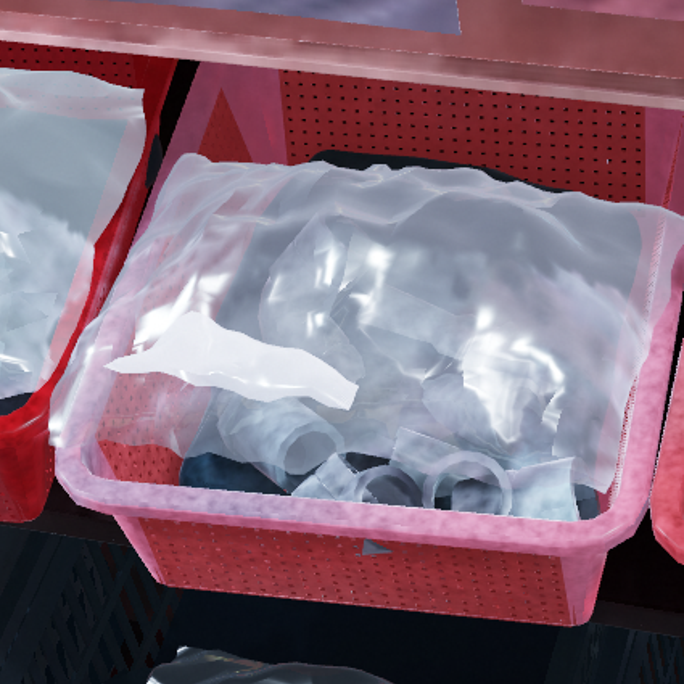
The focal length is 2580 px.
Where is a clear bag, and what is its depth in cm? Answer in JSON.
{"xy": [224, 332], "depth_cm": 116.6}
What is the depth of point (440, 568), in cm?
122.0
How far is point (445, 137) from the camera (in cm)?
143.8
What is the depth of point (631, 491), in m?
1.166
